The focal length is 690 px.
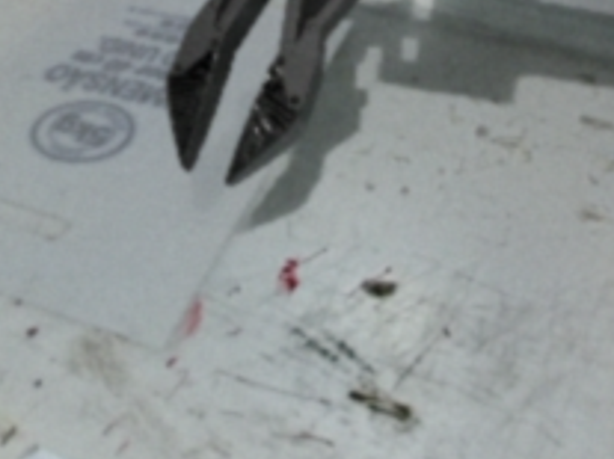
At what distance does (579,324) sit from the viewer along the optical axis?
0.44 meters

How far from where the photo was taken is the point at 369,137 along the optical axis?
0.55 m

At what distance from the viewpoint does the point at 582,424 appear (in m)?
0.38

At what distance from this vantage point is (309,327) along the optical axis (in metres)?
0.41

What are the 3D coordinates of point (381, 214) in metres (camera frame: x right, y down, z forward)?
(0.046, -0.008, 0.488)

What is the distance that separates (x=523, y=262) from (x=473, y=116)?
15.7 cm

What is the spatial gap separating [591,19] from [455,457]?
0.46 meters

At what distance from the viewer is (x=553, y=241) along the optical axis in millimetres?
487

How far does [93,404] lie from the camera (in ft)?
1.15

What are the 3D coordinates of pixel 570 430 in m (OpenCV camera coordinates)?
(0.131, 0.106, 0.380)

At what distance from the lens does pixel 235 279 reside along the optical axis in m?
0.43

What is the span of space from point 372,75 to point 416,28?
3.70 inches

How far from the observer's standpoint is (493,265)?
0.46 m

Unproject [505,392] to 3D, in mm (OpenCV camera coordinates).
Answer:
(103, 89, 393)

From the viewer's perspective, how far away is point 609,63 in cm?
65.7

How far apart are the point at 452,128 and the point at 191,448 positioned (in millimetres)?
337
